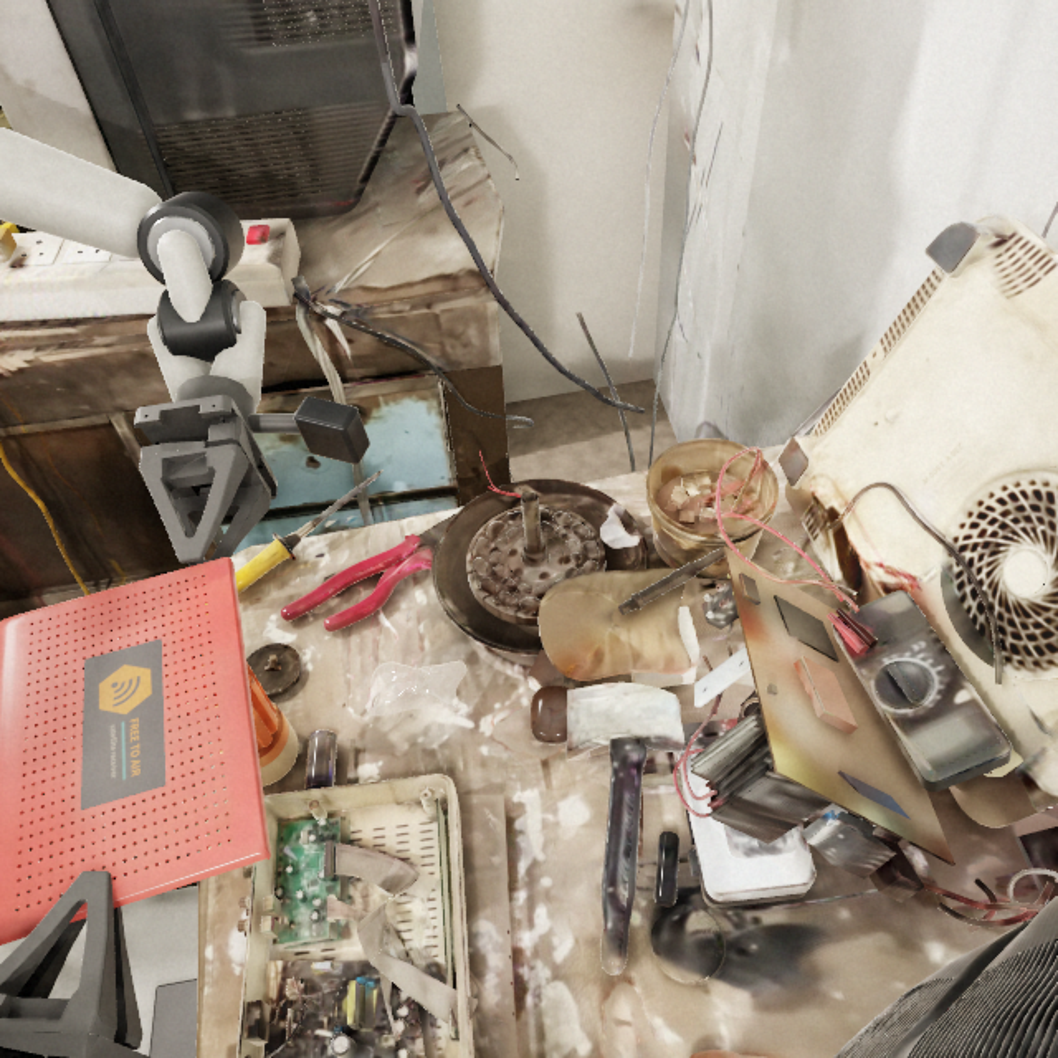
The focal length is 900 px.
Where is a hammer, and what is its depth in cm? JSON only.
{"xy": [576, 714], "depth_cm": 71.0}
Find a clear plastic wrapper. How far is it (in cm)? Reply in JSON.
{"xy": [404, 691], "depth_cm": 75.7}
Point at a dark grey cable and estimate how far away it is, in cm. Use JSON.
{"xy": [467, 240], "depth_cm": 82.1}
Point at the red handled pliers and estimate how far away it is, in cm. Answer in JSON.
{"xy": [412, 561], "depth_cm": 84.9}
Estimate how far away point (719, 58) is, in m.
1.34
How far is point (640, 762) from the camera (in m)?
0.67
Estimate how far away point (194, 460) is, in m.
0.59
